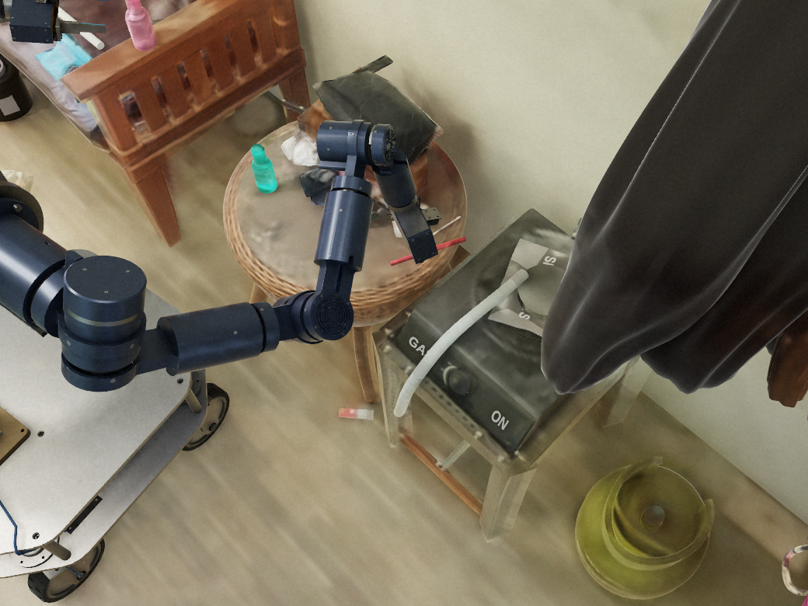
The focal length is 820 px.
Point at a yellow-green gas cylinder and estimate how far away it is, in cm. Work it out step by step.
Location: (628, 517)
Opposite edges: (599, 583), (685, 479)
Apparent span = √((685 − 599)² + (583 − 479)²) = 135 px
Actual span ≈ 27.8 cm
Distance from the camera = focal length × actual span ÷ apparent span = 820 × 27.8 ÷ 135 = 168.9 cm
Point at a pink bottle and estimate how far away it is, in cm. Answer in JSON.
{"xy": [142, 23], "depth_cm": 168.8}
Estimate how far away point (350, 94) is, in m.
1.643
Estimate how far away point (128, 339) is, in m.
1.002
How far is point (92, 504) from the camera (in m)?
1.611
